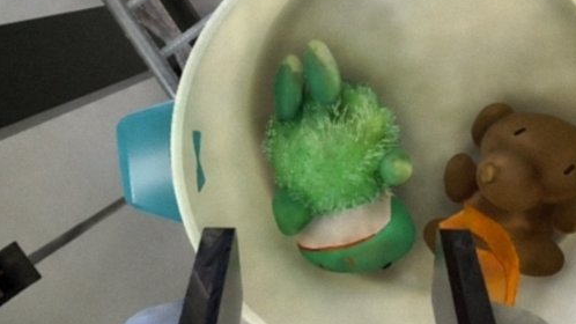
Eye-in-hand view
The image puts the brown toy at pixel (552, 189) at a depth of 0.209 metres.
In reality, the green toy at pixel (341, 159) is 0.041 metres wide.
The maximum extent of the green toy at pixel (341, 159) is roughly 0.072 metres.
